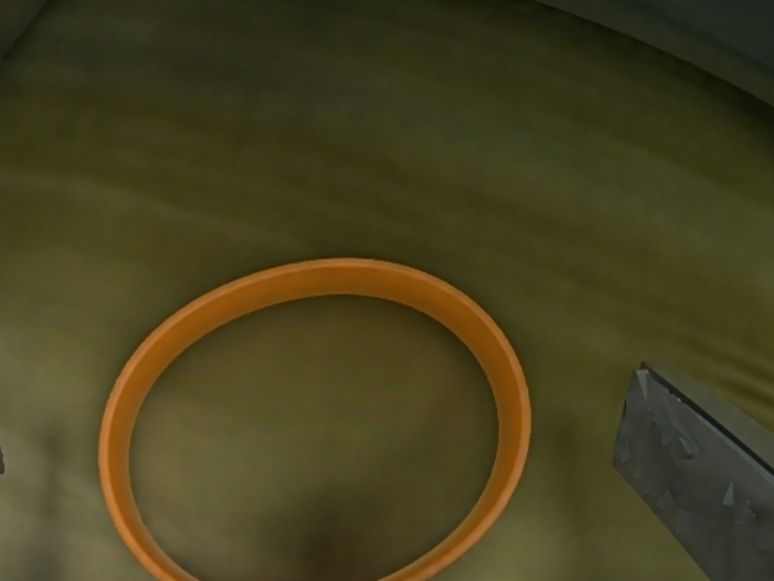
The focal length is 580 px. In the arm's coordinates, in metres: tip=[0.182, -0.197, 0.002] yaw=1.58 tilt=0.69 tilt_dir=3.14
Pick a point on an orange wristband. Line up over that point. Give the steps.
Orange wristband: pixel (113, 482)
Going straight down, the gripper lands at: (306, 460)
Error right in the picture ≈ -0.031 m
Error up in the picture ≈ -0.005 m
Picture right, in the arm's axes = (cos(yaw), sin(yaw)) = (cos(1.58), sin(1.58)) = (-0.009, 1.000)
Picture up, in the arm's axes = (-sin(yaw), cos(yaw)) = (-1.000, -0.009)
Move = error right × picture right + error up × picture up = -0.031 × (-0.009, 1.000) + (-0.005) × (-1.000, -0.009) = (0.005, -0.031) m
Target = tip + move = (0.182, -0.197) + (0.005, -0.031) = (0.187, -0.228) m
Length of the move = √(0.005² + (-0.031)²) = 0.031 m
Already lined up (within 0.02 m)? 0.031 ≥ 0.02, so no
